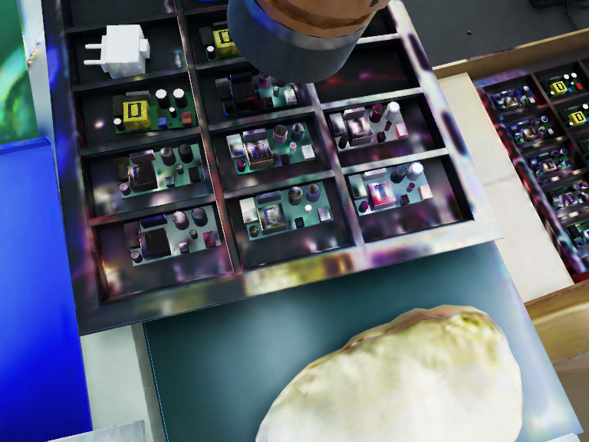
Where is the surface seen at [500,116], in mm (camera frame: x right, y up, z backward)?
(375, 190, -861)

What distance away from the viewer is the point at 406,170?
43.4 centimetres

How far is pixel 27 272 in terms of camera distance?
1.485 ft

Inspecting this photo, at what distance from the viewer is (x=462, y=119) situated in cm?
81.6

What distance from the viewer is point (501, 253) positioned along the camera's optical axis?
732 mm

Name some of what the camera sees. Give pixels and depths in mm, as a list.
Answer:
- white boxy casing [120, 58]: 456 mm
- green circuit board [144, 106]: 447 mm

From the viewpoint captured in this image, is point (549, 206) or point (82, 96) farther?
point (549, 206)

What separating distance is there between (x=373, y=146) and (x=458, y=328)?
0.187 meters

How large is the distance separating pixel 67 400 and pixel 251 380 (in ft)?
0.504

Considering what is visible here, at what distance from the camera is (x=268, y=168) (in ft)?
1.470

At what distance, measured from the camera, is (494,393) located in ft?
1.235

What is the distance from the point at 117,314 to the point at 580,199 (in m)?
0.752

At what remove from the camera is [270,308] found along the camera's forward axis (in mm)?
456

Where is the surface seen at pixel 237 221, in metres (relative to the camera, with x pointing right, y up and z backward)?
(-0.051, 0.000, -0.433)

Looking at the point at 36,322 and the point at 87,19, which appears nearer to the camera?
the point at 36,322

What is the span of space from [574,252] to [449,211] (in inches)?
16.95

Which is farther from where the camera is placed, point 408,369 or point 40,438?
point 40,438

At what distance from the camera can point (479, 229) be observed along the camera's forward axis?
1.371 ft
